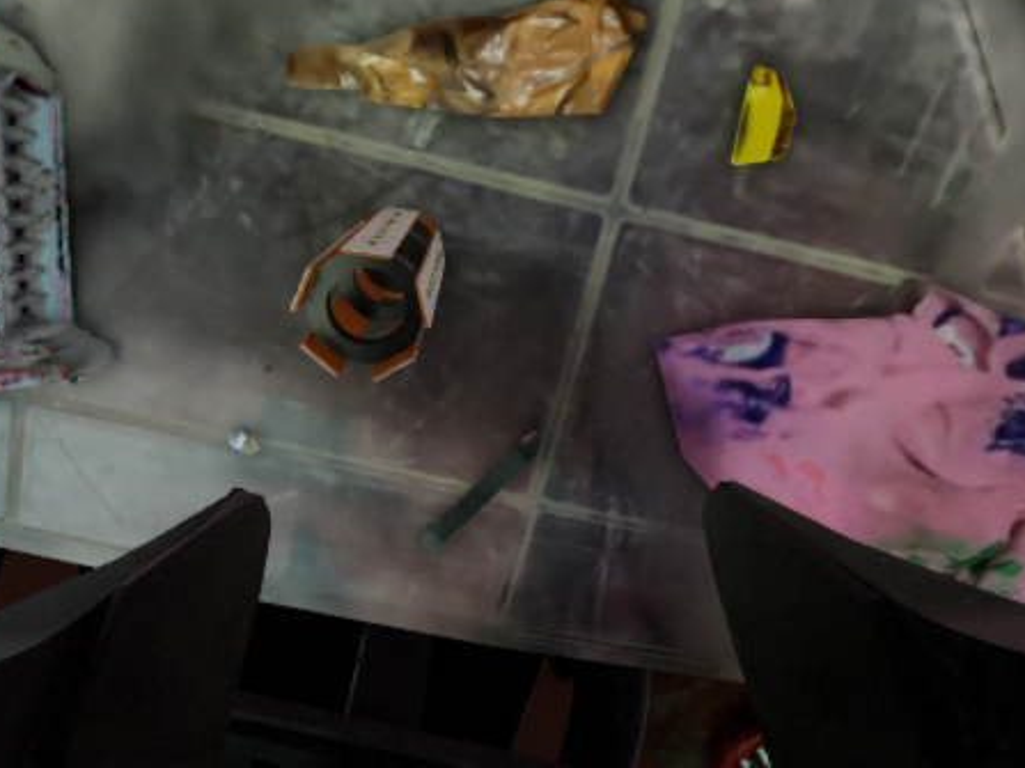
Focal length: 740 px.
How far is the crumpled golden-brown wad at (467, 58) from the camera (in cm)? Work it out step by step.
True size ~ 13.5 cm
Opposite edges: (286, 71), (632, 48)
Size in pixels = sqrt((632 - 286)**2 + (71 - 48)**2) = 347 px
Depth = focal length * true size / size in pixels = 740 * 13.5 / 347 = 28.8 cm
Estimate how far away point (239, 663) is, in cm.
13.0
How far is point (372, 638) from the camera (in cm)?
47.1
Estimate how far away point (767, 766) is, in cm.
122.8
